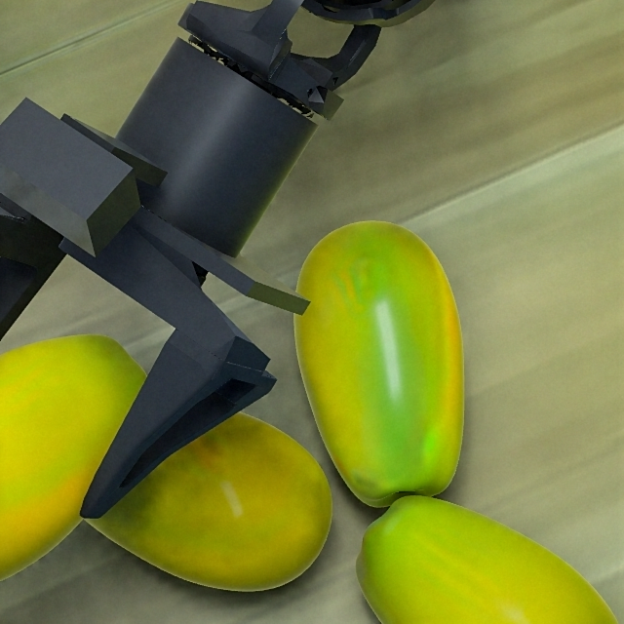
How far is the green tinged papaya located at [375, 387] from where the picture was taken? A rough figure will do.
~33 inches
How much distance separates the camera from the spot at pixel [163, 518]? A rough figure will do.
~33 inches
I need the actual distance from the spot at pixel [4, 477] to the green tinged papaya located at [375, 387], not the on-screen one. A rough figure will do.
~7 inches
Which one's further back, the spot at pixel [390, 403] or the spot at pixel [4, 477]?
the spot at pixel [390, 403]
